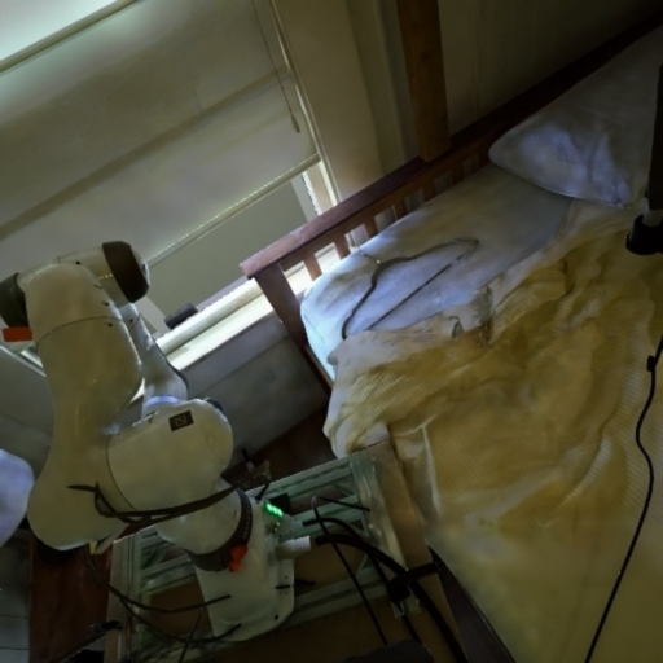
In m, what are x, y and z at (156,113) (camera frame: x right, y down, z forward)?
(-0.352, -0.438, 0.914)

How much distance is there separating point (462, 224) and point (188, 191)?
2.295 ft

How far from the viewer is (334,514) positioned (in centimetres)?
81.7

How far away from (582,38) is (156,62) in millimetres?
1245

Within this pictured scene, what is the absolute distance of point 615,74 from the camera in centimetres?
114.4

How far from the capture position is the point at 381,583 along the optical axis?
0.73m

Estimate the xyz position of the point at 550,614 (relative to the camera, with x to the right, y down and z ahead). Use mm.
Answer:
(322, 415, 669)

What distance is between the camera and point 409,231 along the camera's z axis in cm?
124.7

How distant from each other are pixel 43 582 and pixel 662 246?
1587 mm

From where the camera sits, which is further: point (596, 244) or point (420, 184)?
point (420, 184)

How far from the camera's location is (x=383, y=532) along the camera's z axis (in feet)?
2.55

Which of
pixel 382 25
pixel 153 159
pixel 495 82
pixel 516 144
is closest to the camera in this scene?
pixel 153 159

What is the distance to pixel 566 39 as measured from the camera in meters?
1.33

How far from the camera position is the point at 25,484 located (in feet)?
3.57

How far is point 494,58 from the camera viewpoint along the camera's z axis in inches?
49.36

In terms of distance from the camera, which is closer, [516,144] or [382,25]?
[382,25]

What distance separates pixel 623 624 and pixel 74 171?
1205 millimetres
